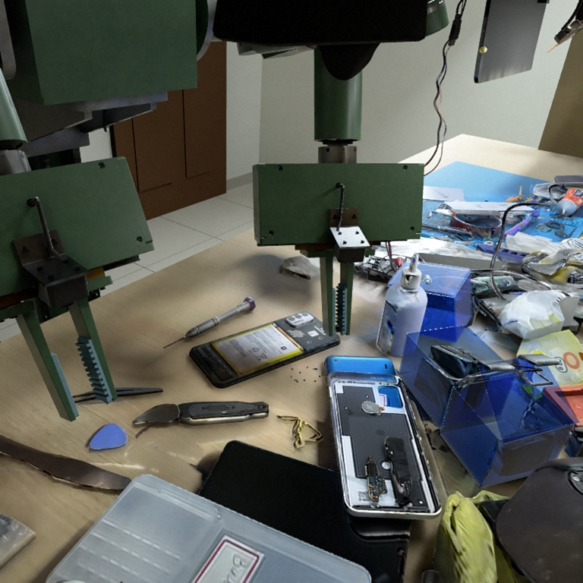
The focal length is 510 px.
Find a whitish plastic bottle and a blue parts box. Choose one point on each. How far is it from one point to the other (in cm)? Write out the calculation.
Whitish plastic bottle: at (404, 317), depth ≈ 55.2 cm
Blue parts box: at (541, 425), depth ≈ 41.0 cm
Gap across the image ≈ 11.2 cm
Depth gap = 55.2 - 41.0 = 14.2 cm
Distance = √(gap across the image² + depth gap²) = √(11.2² + 14.2²) = 18.1 cm
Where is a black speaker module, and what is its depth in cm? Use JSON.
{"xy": [405, 486], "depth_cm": 39.7}
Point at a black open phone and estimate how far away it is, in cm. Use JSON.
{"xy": [229, 356], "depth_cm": 54.9}
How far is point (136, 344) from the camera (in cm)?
57.2
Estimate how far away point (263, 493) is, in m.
0.394
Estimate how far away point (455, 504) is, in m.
0.369
